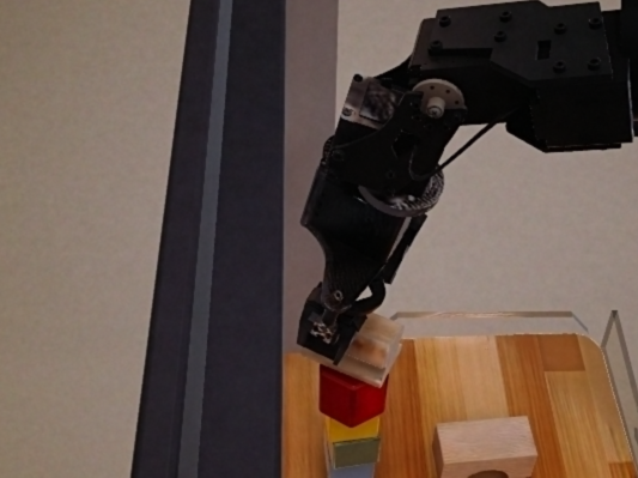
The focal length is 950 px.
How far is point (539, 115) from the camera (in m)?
0.341
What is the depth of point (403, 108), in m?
0.368
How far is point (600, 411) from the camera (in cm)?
66.4
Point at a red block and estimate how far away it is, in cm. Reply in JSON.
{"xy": [348, 392], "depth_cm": 51.7}
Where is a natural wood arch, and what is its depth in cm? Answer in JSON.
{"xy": [511, 434], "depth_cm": 61.4}
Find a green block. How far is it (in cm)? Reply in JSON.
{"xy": [340, 460], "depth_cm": 58.4}
